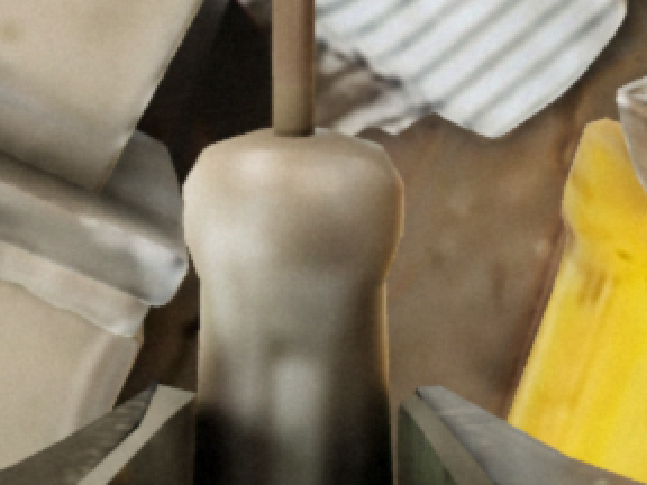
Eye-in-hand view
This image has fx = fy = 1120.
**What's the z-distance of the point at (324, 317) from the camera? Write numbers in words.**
ten centimetres

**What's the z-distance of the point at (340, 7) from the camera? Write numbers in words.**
twenty-nine centimetres

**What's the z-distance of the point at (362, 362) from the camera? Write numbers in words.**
ten centimetres

